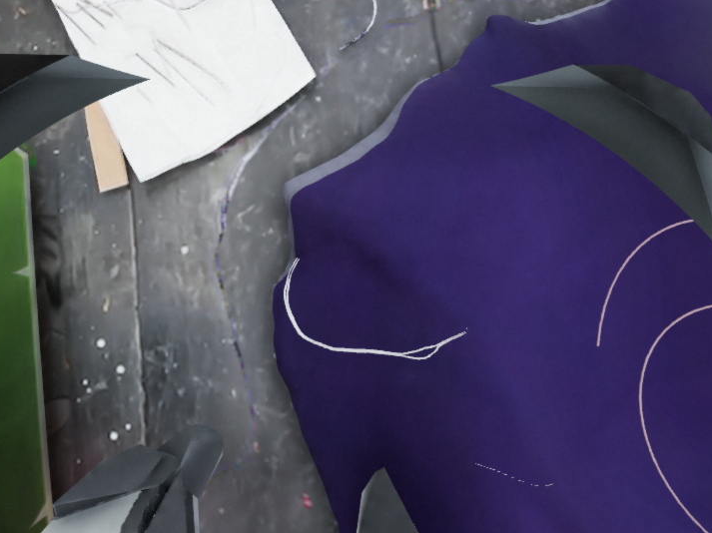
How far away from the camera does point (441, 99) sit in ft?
0.509

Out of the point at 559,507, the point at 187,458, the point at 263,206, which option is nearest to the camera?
the point at 187,458

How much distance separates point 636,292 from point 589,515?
54 millimetres

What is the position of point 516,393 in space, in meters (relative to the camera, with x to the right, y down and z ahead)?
(0.039, 0.031, 0.142)

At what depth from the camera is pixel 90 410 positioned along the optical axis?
16.7cm

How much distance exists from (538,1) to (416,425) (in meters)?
0.126

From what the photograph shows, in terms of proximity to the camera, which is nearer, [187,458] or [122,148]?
[187,458]

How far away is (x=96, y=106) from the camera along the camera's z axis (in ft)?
0.573

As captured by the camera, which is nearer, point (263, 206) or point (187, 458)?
point (187, 458)

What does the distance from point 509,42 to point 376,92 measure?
40 millimetres

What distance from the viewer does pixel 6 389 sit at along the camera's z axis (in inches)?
5.45

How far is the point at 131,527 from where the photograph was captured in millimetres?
86

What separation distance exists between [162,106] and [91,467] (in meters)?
0.114

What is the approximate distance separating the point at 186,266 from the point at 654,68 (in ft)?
0.470

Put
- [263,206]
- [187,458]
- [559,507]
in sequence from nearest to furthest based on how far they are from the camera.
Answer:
[187,458] → [559,507] → [263,206]

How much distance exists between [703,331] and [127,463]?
0.131 m

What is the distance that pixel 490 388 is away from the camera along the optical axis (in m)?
0.143

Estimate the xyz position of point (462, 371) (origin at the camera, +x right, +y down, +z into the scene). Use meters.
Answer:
(0.027, 0.026, 0.145)

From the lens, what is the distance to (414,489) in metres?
0.145

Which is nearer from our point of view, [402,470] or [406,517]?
[406,517]

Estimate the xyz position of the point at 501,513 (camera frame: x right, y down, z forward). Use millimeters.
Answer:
(35, 59, 141)

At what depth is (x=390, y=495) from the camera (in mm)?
123

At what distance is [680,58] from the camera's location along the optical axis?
0.480 feet
